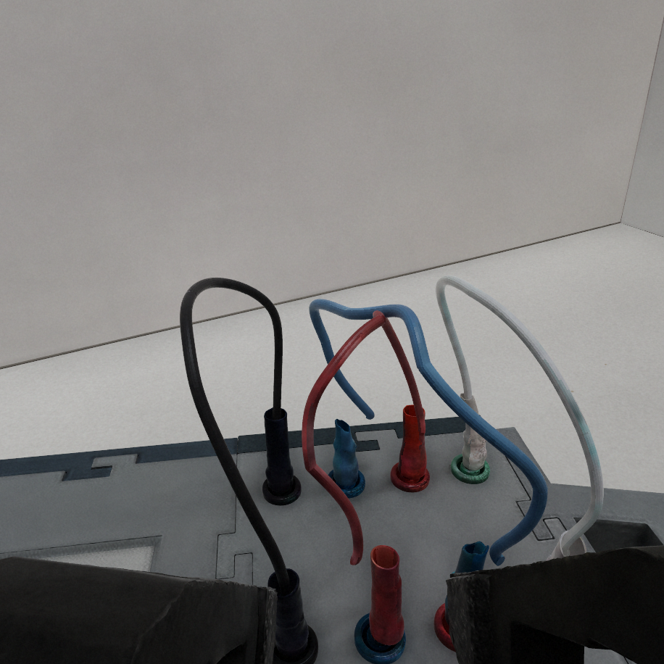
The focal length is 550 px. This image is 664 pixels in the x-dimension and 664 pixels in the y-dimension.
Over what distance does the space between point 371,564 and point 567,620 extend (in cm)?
6.7

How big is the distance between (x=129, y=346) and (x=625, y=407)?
369 millimetres

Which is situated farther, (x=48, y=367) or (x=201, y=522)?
(x=48, y=367)

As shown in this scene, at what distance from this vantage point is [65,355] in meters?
0.43

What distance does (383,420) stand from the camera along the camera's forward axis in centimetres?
36.2

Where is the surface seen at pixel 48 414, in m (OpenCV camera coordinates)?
(-0.190, 0.055, 0.370)

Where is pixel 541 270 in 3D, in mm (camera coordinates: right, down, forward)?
(214, -63, 571)

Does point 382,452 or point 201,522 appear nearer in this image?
point 201,522

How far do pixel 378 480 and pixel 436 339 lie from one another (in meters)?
0.27

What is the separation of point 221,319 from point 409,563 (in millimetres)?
349

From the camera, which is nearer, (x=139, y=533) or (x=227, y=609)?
(x=227, y=609)

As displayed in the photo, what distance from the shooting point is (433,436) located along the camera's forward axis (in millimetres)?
216

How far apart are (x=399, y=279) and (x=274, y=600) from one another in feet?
1.53

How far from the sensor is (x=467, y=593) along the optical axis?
0.307ft

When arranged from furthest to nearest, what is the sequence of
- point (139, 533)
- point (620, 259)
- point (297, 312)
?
point (620, 259)
point (297, 312)
point (139, 533)

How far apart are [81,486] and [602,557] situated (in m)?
0.18

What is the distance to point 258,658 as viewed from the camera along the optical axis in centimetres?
9.0

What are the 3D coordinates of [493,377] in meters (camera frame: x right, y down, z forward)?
(0.118, 0.033, 0.405)

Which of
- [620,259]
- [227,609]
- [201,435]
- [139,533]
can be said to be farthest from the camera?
[620,259]

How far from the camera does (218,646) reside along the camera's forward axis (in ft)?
0.22

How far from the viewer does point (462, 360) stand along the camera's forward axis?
0.18 metres

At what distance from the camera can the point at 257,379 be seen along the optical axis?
0.40 meters

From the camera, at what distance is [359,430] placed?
0.22 m
